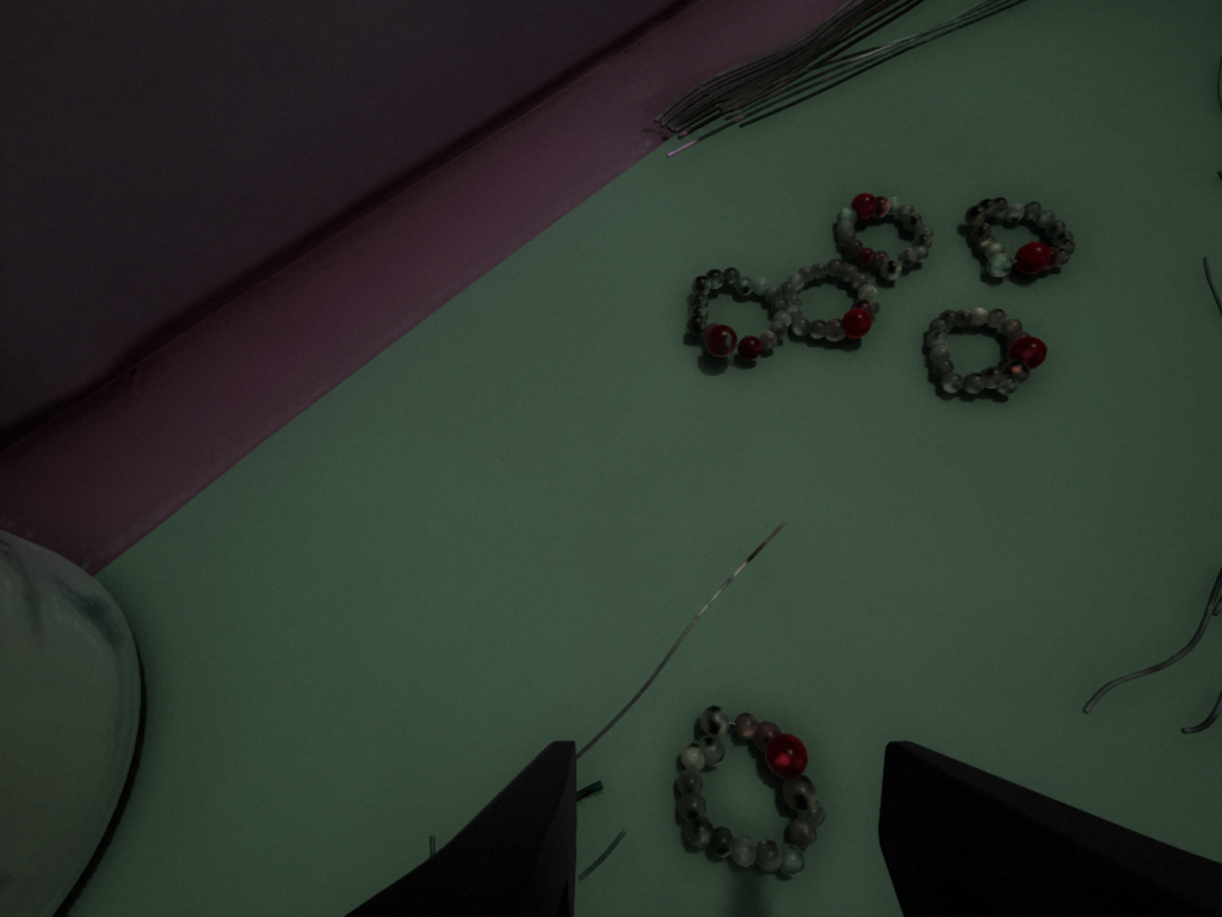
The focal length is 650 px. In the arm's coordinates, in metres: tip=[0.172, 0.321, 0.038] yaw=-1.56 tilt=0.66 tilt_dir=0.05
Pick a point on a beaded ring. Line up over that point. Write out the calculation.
Beaded ring: pixel (782, 757)
Where the gripper would land: (698, 788)
Offset right in the picture ≈ 0.014 m
Offset up in the picture ≈ 0.005 m
Picture right, in the arm's axes = (cos(yaw), sin(yaw)) = (cos(-1.56), sin(-1.56)) = (0.011, -1.000)
Picture up, in the arm's axes = (-sin(yaw), cos(yaw)) = (1.000, 0.011)
Move = offset right * picture right + offset up * picture up = 0.014 * (0.011, -1.000) + 0.005 * (1.000, 0.011) = (0.005, -0.014) m
Goal = tip + move = (0.172, 0.321) + (0.005, -0.014) = (0.177, 0.307) m
Length of the move = sqrt(0.005^2 + (-0.014)^2) = 0.015 m
Lined up already (within 0.02 m)? 0.015 < 0.02, so yes
